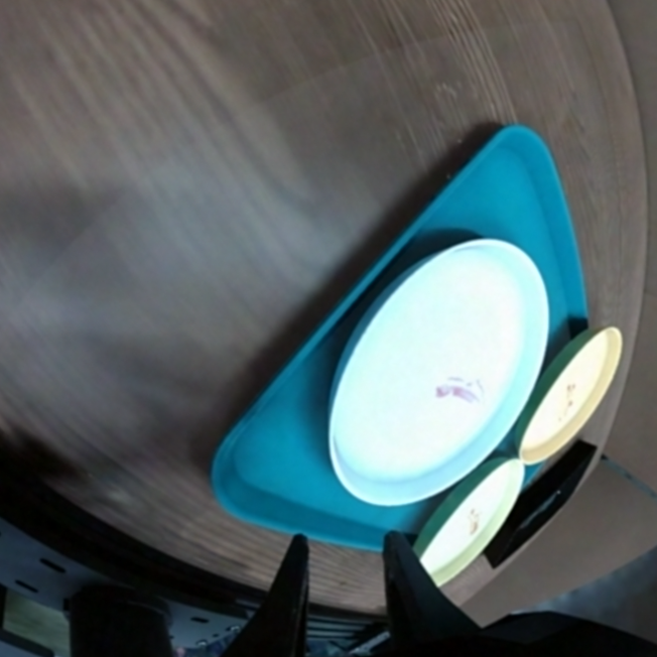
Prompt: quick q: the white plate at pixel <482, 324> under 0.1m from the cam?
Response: no

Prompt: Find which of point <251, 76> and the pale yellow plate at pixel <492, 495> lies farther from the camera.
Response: the pale yellow plate at pixel <492, 495>

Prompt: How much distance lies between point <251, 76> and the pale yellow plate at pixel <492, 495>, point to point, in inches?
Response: 17.3in

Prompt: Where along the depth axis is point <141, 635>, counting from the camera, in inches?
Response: 3.8in

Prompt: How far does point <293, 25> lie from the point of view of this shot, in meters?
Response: 0.104m

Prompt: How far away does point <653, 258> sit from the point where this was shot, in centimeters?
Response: 38.0cm

